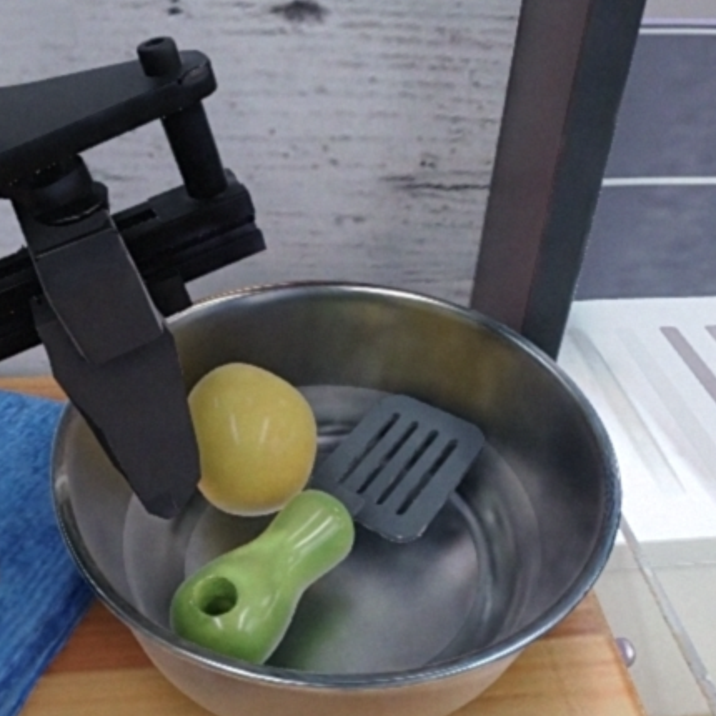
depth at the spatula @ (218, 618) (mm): 129
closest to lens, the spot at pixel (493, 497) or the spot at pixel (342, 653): spot at pixel (342, 653)
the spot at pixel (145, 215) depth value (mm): 107
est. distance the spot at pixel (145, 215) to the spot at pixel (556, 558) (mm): 106
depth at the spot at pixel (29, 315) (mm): 103
